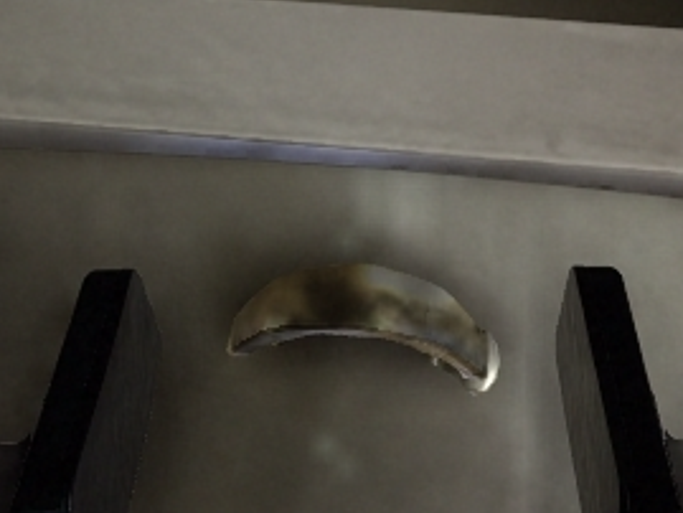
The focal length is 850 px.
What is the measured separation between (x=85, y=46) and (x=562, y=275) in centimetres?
10.5

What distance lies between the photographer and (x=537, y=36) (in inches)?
6.55

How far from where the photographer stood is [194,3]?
6.86 inches

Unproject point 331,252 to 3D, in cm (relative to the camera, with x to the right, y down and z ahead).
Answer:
(-0.2, -0.1, 15.6)

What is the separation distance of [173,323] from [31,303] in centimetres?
2.7

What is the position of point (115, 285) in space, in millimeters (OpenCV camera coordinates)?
(-32, 4, 123)

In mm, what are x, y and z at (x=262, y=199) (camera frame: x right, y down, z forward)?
(-15, -11, 162)

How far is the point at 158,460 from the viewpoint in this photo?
0.477ft

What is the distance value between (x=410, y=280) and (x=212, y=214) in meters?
0.044

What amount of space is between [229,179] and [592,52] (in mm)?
77

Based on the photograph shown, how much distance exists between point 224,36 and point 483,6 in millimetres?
456

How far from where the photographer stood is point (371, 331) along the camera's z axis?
136mm

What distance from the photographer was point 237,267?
15.7 cm

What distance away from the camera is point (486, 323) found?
0.150 metres

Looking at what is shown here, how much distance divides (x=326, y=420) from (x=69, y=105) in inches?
3.11

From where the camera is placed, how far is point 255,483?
0.142 metres

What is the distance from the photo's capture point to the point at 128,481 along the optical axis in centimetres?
12.4

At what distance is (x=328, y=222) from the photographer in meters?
0.159
